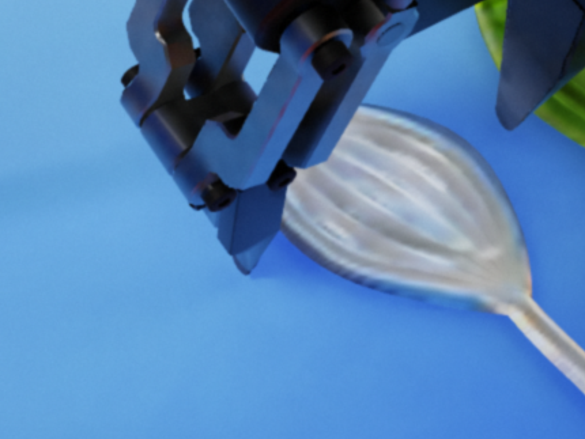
Operator: What's the camera's distance to the surface at (373,332)? Tell me briefly.
Robot: Estimated at 0.410 m.
Operator: Is the distance from the camera to the surface at (2,34) greater than the distance to the surface at (544,272)?
Robot: yes
Operator: Guess how far the white petal at (399,205) is from the lens. Tell me briefly.
Robot: The depth is 0.424 m.
Operator: Can you measure the white petal at (399,205) to the surface at (544,272)? Tell me briefly.
Robot: My estimate is 0.033 m.
Operator: Not the pixel distance, the real one: how far is the surface at (434,220) from the surface at (238,98)? Tell me briefly.
Robot: About 0.076 m.
